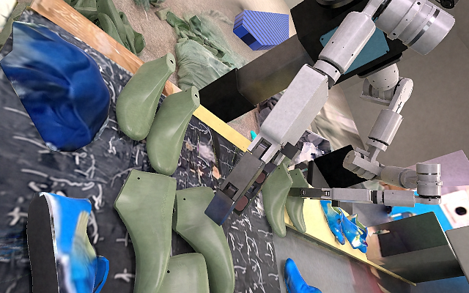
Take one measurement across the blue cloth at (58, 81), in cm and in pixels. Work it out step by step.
Actual size: about 23.6 cm
Opposite edges: (23, 22), (93, 141)
Size in pixels = sqrt((93 - 23)^2 + (141 - 22)^2) = 138 px
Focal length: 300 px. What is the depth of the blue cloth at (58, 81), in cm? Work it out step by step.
Depth = focal length * actual size / size in pixels = 300 * 23.6 / 138 = 51.3 cm
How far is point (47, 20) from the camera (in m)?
0.567
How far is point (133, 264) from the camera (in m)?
0.511
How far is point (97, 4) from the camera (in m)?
1.654
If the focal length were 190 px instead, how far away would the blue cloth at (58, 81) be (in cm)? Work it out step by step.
Depth = focal length * actual size / size in pixels = 190 * 23.6 / 138 = 32.5 cm
